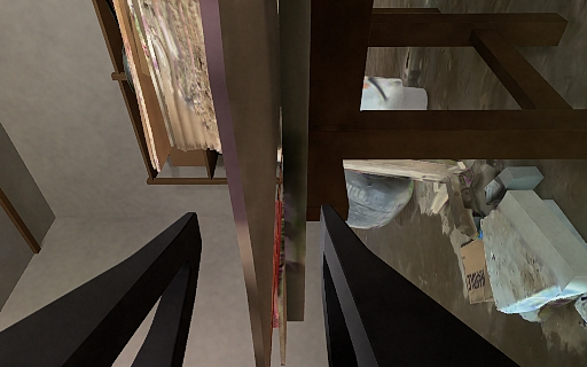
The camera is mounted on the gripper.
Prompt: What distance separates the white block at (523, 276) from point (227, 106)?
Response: About 0.703m.

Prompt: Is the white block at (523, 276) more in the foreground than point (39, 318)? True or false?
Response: False.

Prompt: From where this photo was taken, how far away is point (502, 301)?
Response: About 0.711m.

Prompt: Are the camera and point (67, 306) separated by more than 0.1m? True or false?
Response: False.

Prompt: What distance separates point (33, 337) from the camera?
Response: About 0.063m.

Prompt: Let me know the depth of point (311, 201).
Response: About 0.357m.

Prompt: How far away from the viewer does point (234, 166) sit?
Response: About 0.084m.

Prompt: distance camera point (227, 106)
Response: About 0.075m.

